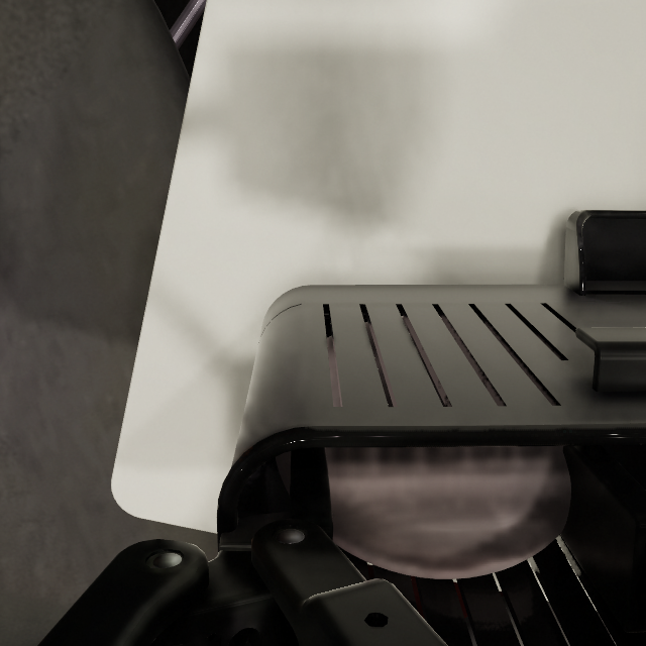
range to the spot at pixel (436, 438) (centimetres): 12.8
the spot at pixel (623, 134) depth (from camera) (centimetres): 22.7
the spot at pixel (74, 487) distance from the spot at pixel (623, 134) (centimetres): 43.4
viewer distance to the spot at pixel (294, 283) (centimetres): 23.5
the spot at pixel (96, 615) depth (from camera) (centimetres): 9.9
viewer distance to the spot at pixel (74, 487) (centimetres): 53.1
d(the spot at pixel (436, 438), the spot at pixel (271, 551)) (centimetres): 3.3
